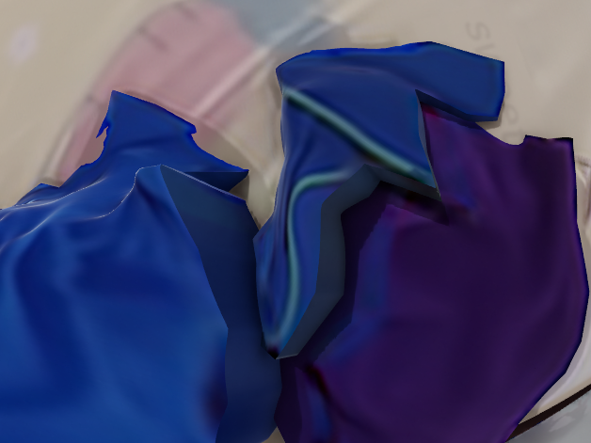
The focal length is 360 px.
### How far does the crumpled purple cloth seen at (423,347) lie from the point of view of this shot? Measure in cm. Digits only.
21.9

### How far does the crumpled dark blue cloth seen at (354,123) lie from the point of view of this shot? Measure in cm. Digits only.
20.0

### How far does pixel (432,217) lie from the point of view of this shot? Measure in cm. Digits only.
22.5

